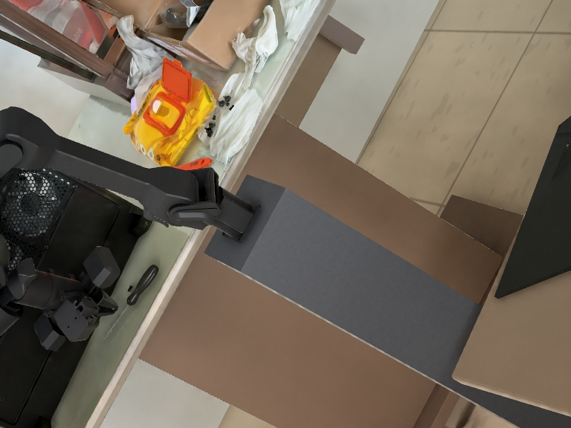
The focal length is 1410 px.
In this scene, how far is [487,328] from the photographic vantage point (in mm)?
2162

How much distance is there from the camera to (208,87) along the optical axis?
96.16 inches

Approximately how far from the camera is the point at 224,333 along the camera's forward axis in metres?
2.658

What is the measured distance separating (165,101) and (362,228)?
50.0cm

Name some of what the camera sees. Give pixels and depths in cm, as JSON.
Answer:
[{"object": "crumpled white wipe", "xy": [268, 35], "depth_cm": 232.7}, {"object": "yellow wet wipes pack", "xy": [156, 132], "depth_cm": 247.1}, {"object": "black handled screwdriver", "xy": [132, 299], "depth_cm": 228.4}]

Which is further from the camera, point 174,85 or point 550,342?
point 174,85

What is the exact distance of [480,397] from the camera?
2.298 meters

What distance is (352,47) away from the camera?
3245mm

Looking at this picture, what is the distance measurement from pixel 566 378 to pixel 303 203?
1.498 feet

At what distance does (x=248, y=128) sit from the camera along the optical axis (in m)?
2.256

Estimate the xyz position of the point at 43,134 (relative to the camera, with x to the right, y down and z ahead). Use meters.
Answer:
(-0.343, -0.113, 2.001)

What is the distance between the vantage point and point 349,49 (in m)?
3.244

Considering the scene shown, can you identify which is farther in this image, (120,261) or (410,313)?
(120,261)

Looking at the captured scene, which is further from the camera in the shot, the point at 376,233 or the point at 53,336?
the point at 376,233

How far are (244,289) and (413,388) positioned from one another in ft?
1.471

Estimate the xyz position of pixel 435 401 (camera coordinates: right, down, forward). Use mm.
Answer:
(304, 381, 2868)

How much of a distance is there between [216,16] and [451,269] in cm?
78.2

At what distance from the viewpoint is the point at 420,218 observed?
2.805 meters
